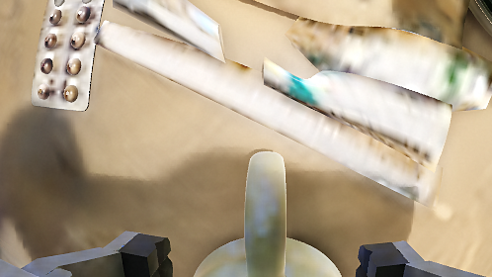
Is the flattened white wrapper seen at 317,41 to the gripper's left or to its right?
I'd say right.

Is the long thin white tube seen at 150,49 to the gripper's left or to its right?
I'd say left.

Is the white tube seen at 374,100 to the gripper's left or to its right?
I'd say right.

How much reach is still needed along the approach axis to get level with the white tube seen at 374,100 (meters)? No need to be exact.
The white tube seen at 374,100 is 0.07 meters ahead.

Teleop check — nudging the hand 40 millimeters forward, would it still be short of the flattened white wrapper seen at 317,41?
yes

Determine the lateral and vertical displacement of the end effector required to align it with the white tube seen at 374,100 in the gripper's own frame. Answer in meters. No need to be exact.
Move the gripper 0.06 meters right and 0.05 meters up.

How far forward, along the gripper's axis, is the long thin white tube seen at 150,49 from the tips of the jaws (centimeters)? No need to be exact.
That'd be 8 centimeters.

